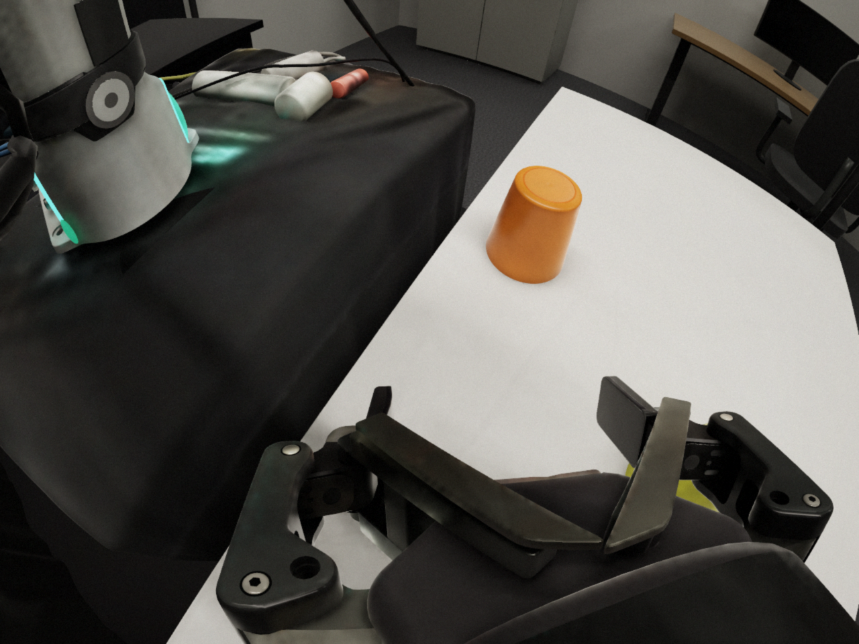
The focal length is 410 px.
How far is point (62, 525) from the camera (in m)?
0.742
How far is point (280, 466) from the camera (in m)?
0.095
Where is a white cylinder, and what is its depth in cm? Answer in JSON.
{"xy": [309, 92], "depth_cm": 37.1}
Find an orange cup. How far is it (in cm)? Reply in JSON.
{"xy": [535, 230], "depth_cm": 31.2}
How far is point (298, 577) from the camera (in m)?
0.064
